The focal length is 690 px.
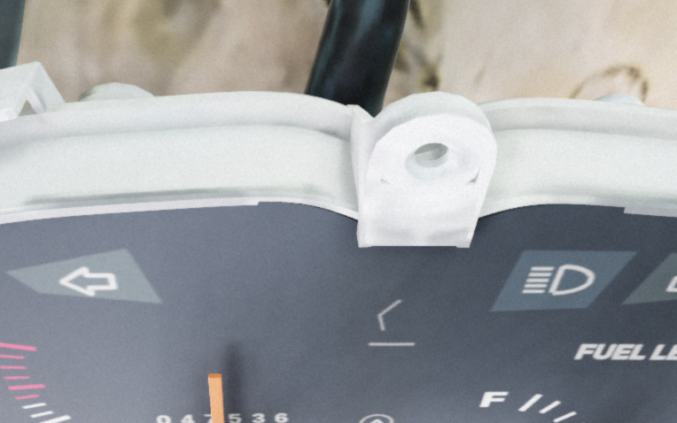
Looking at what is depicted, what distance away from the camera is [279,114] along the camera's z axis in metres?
0.105

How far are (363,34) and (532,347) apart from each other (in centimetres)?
6.5

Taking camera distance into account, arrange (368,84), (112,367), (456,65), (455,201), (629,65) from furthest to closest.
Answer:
(629,65)
(456,65)
(368,84)
(112,367)
(455,201)

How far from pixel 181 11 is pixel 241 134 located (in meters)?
0.068

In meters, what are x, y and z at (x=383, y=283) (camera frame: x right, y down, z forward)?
(0.007, 0.011, 0.108)

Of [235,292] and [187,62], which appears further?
[187,62]

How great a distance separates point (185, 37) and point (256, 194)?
0.080 metres

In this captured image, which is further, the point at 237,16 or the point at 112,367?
the point at 237,16

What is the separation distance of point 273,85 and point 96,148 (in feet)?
0.253

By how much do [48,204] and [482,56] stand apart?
12.8cm

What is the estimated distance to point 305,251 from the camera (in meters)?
0.102

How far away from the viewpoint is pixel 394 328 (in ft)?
0.380

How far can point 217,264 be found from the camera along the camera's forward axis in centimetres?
10.3

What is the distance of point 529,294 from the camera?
112 mm

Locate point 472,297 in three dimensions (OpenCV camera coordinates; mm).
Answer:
(22, 14, 112)

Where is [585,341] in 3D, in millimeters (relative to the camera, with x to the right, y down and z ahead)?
(43, 23, 122)

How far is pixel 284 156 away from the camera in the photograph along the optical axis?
10.1cm

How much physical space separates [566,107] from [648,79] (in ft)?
0.404

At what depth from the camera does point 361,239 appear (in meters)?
0.097

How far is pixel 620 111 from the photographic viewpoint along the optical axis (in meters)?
0.109

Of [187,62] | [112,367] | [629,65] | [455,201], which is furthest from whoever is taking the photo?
[629,65]

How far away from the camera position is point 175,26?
0.522ft

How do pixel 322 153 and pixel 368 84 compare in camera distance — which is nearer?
pixel 322 153
